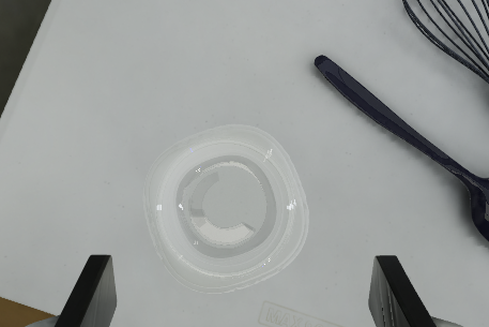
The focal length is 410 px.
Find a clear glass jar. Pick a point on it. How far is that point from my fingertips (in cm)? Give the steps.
Where the fingertips would meet: at (240, 256), depth ≈ 15.2 cm
Clear glass jar: at (219, 204), depth ≈ 33.9 cm
Ahead = object depth - fingertip depth = 33.9 - 15.2 = 18.7 cm
Right of the fingertips ≈ -1.3 cm
Down from the fingertips ≈ 1.6 cm
Distance = √(ahead² + right² + down²) = √(18.7² + (-1.3)² + 1.6²) = 18.8 cm
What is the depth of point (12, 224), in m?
0.339
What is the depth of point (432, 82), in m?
0.366
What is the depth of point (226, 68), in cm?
36.6
